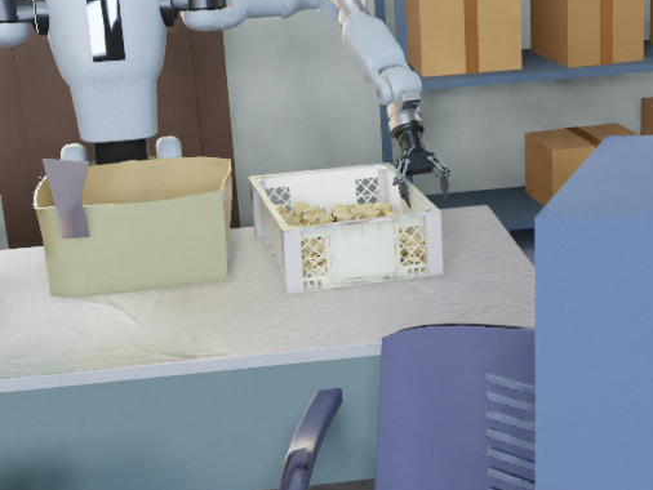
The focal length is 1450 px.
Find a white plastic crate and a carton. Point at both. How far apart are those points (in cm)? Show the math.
White plastic crate: at (354, 253), depth ≈ 294.1 cm
Carton: at (78, 201), depth ≈ 285.5 cm
Difference in the image plane ≈ 55.0 cm
Depth difference = 294.1 − 285.5 = 8.6 cm
Straight-line distance = √(difference in the image plane² + depth difference²) = √(55.0² + 8.6²) = 55.7 cm
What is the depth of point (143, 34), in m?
3.183
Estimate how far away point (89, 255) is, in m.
2.921
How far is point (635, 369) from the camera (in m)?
1.524
